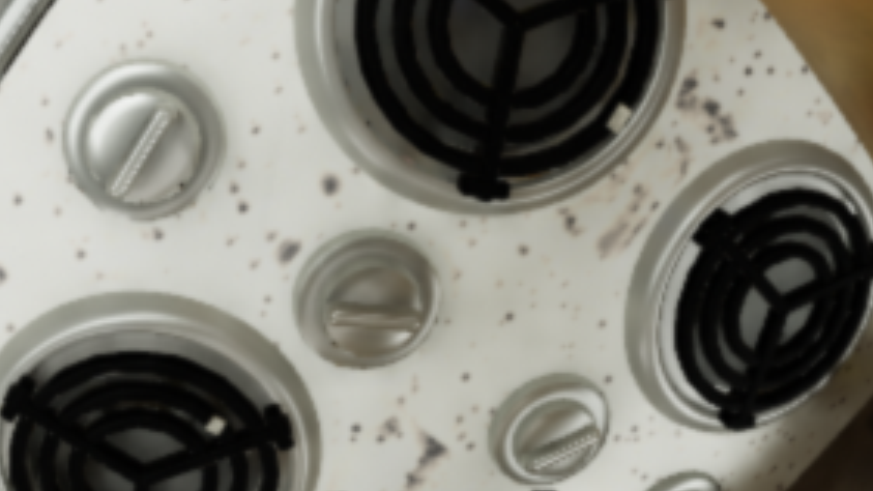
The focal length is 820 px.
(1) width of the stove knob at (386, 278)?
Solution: Roughly 0.052 m.
